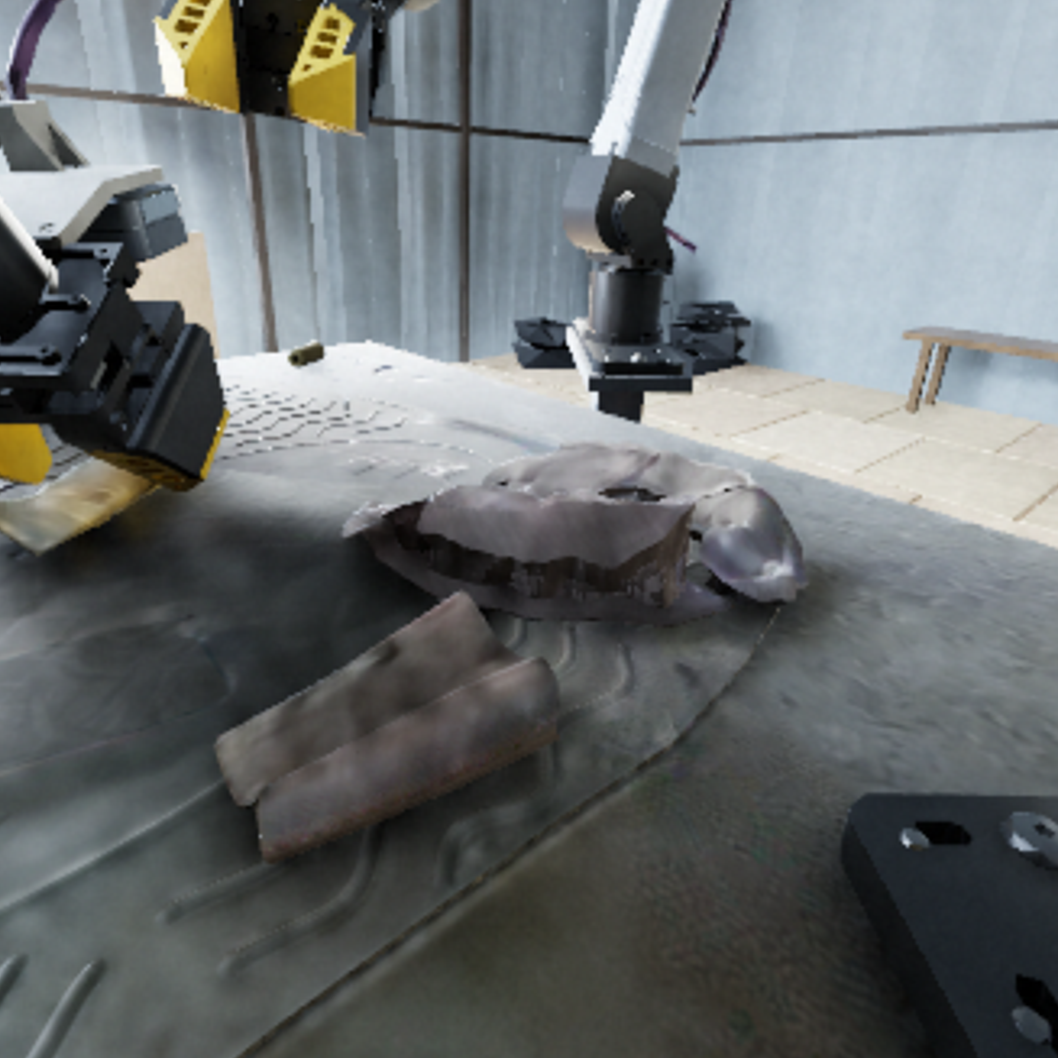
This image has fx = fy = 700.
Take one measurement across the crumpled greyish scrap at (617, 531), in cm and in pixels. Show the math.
True size ≈ 17.0 cm
Edges: (346, 518), (798, 541)
Apparent size = √((798 - 346)² + (541 - 518)²) = 453 px
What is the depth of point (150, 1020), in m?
0.115
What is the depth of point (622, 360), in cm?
54.0
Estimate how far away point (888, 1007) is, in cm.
12.2
